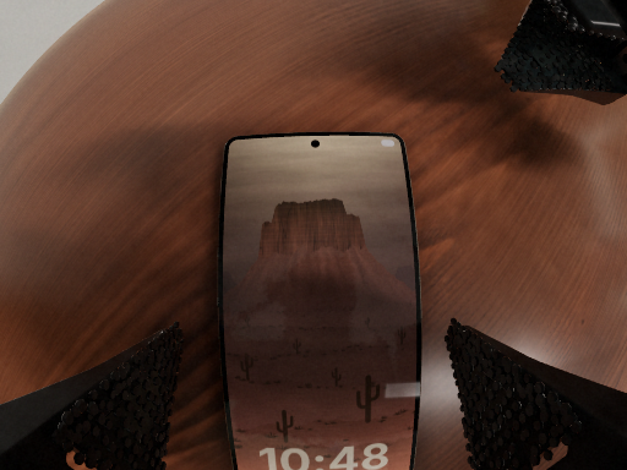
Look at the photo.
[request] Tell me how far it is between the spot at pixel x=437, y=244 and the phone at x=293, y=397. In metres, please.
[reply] About 0.085 metres apart.
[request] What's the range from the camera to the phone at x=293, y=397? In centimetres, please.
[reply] That's 9.2 centimetres.
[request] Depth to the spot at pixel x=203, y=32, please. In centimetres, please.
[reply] It's 13.6 centimetres away.
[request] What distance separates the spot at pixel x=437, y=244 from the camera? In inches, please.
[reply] It's 4.4 inches away.
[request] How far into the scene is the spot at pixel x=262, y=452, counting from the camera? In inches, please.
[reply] Close to 3.4 inches.
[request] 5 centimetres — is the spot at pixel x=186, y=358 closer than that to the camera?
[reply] No
